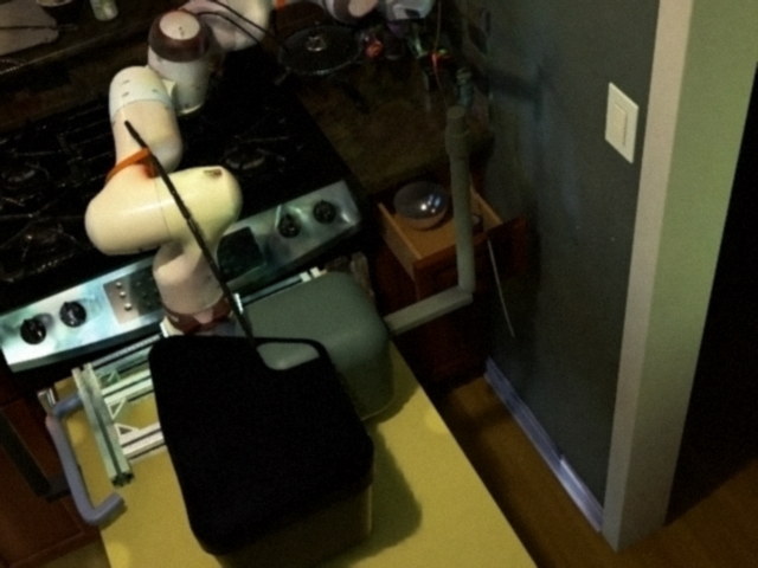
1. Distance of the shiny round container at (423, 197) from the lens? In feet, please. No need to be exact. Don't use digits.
Seven feet.
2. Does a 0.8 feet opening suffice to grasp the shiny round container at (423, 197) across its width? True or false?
True.
